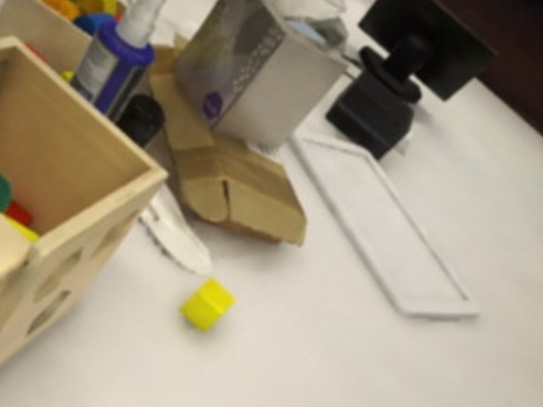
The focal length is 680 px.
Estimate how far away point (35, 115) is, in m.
0.458
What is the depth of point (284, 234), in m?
0.704
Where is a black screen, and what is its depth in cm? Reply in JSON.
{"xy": [405, 34], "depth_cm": 141.1}
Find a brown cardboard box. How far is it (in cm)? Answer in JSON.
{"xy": [243, 203], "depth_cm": 67.3}
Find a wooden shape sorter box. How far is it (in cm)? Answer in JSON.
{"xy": [83, 203], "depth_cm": 47.4}
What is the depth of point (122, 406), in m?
0.488
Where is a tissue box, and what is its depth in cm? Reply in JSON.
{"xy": [236, 72], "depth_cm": 69.6}
